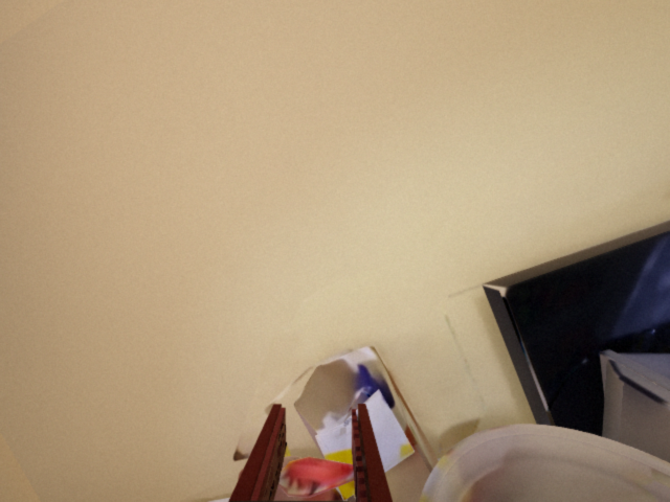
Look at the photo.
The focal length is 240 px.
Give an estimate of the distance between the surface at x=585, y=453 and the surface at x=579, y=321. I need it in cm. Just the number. 8.8
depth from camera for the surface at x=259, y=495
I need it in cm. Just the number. 7.3
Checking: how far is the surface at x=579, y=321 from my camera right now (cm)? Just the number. 18.2
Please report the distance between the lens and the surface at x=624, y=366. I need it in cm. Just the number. 16.2
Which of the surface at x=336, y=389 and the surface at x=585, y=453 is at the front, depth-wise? surface at x=585, y=453
